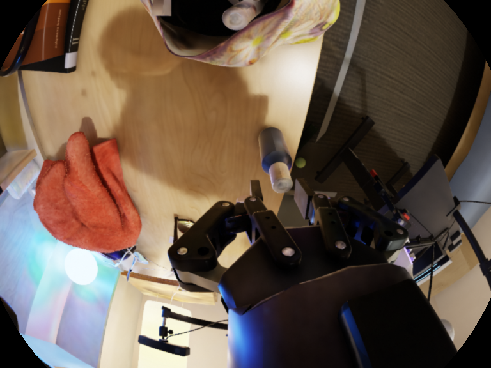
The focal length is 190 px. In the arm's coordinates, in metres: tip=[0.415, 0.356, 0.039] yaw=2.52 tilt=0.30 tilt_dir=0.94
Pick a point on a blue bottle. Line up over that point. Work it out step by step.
Blue bottle: at (272, 153)
Going straight down, the gripper lands at: (276, 184)
Gap right in the image ≈ 0.000 m
Gap up in the image ≈ 0.011 m
Image right, in the arm's axes = (cos(yaw), sin(yaw)) = (cos(2.52), sin(2.52)) = (-0.813, 0.582)
Image up, in the arm's axes = (-sin(yaw), cos(yaw)) = (-0.582, -0.813)
Move = gap right × image right + gap up × image up = 0.000 × (-0.813, 0.582) + 0.011 × (-0.582, -0.813) = (-0.006, -0.009) m
Target = tip + move = (0.415, 0.356) + (-0.006, -0.009) = (0.409, 0.347) m
Length of the move = √((-0.006)² + (-0.009)²) = 0.011 m
Lined up before moving (within 0.02 m)? 0.011 < 0.02, so yes
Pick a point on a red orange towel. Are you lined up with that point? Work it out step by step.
Red orange towel: at (93, 219)
Going straight down, the gripper lands at: (276, 184)
Gap right in the image ≈ -0.297 m
Gap up in the image ≈ -0.089 m
Image right, in the arm's axes = (cos(yaw), sin(yaw)) = (cos(2.52), sin(2.52)) = (-0.813, 0.582)
Image up, in the arm's axes = (-sin(yaw), cos(yaw)) = (-0.582, -0.813)
Move = gap right × image right + gap up × image up = -0.297 × (-0.813, 0.582) + (-0.089) × (-0.582, -0.813) = (0.293, -0.100) m
Target = tip + move = (0.415, 0.356) + (0.293, -0.100) = (0.708, 0.256) m
Length of the move = √(0.293² + (-0.100)²) = 0.310 m
Lined up (within 0.02 m)? 0.310 ≥ 0.02, so no
